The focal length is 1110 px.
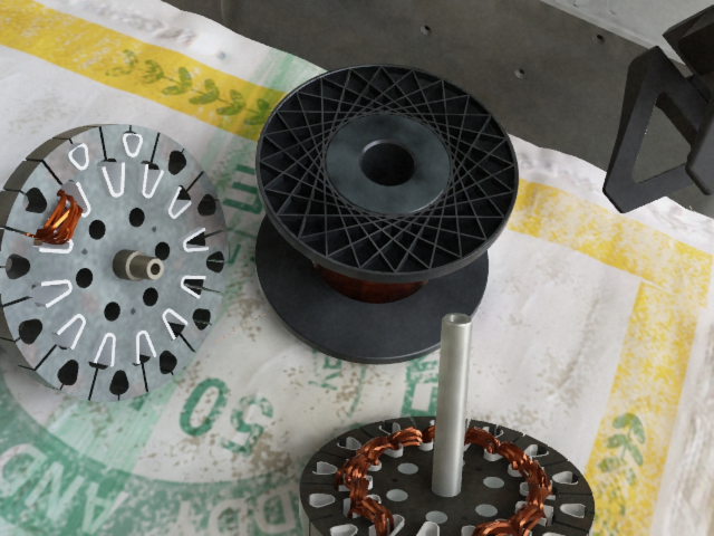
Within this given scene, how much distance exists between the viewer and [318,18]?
89.6 cm

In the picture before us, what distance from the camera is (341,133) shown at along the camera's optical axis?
20.25 inches

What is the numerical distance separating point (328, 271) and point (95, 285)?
11.7 centimetres

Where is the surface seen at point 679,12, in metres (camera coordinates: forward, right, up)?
(0.767, 0.224, 0.176)

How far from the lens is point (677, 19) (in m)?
0.764

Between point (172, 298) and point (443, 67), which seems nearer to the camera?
point (172, 298)

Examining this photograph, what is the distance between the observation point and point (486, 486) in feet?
1.548

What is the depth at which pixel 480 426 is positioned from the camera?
51.9 centimetres

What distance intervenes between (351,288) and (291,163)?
0.073 metres

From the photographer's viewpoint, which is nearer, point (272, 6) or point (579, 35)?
point (579, 35)

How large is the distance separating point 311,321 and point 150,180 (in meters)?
0.107

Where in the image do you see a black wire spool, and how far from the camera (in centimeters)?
(377, 280), 47.9 centimeters

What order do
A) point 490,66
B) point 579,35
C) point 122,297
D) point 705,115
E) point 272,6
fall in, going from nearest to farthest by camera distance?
point 705,115 → point 122,297 → point 579,35 → point 490,66 → point 272,6

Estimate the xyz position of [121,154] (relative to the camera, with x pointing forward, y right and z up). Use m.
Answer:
(0.491, -0.105, 0.050)

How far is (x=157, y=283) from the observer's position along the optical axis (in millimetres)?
513

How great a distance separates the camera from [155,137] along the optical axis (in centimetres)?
50.4

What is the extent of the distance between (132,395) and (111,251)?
68mm

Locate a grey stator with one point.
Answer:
(132,226)

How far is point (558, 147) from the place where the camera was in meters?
0.868
